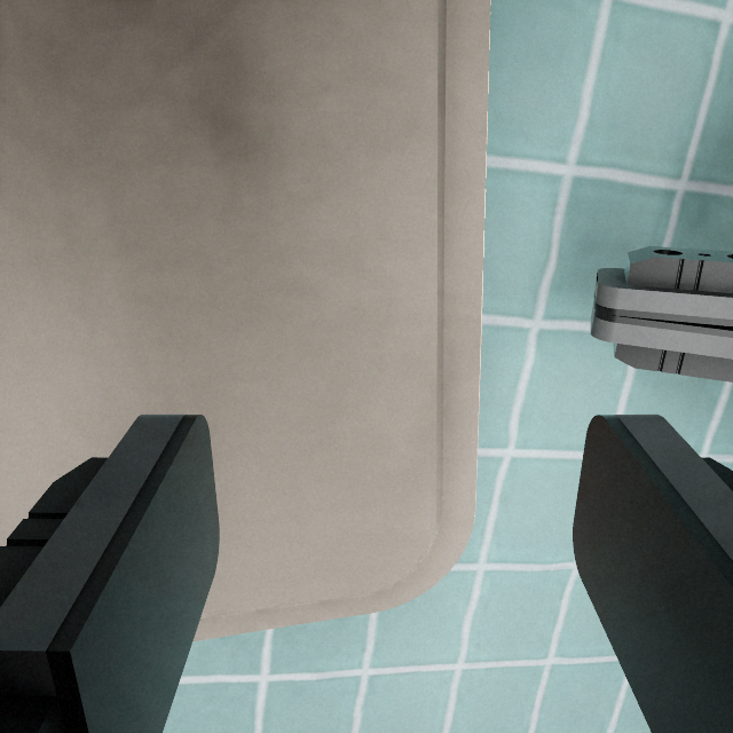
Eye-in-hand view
Of the surface at <567, 387> and the surface at <253, 430>, the one farther from the camera is the surface at <567, 387>.
The scene depth at the surface at <643, 665> is six centimetres.
The photo places the surface at <170, 47> at a depth of twelve centimetres.
